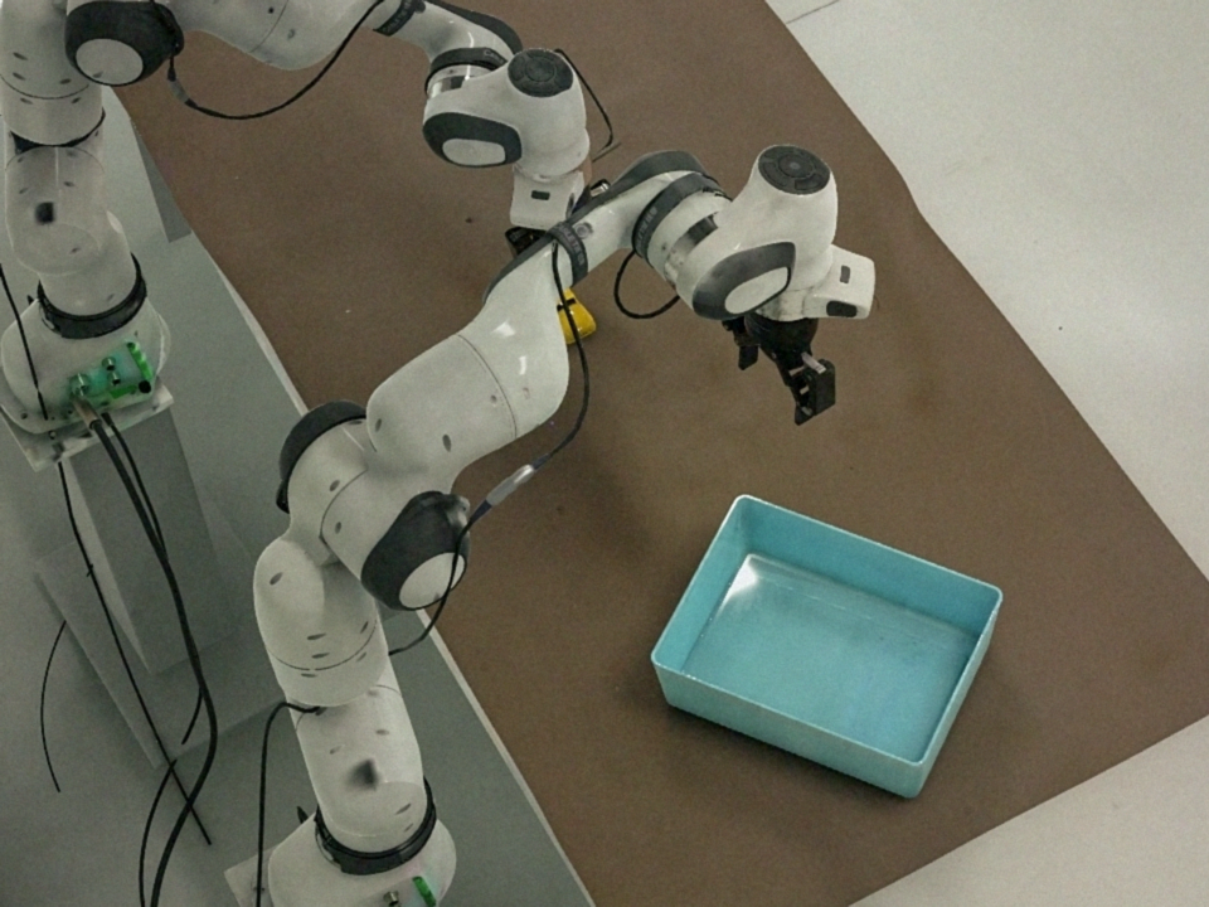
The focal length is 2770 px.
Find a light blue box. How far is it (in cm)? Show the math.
Pixel: (877, 692)
Opposite edges: (687, 588), (964, 697)
Span in the image = √((964 − 687)² + (697 − 588)²) = 298 px
Real span ≈ 33.3 cm
Distance = focal length × real span ÷ span in the image = 2770 × 33.3 ÷ 298 = 309.5 cm
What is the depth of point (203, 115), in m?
3.54
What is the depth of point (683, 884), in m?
2.94
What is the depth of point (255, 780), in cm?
384.8
